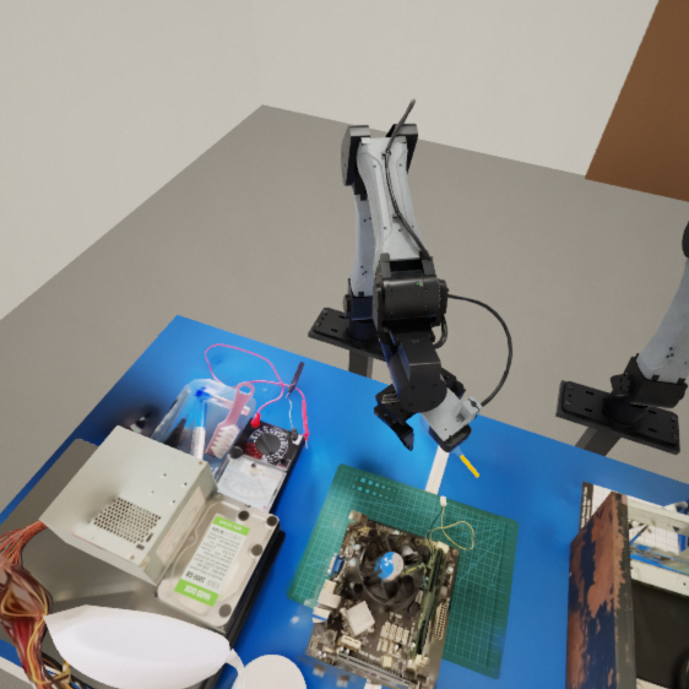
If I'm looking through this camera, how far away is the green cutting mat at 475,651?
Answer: 26.2 in
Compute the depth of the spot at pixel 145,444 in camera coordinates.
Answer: 27.8 in
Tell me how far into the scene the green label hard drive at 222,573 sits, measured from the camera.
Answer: 25.8 in
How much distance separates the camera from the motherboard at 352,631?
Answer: 26.5 in
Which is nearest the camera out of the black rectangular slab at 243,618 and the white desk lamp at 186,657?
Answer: the white desk lamp
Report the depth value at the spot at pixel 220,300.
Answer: 82.7 in
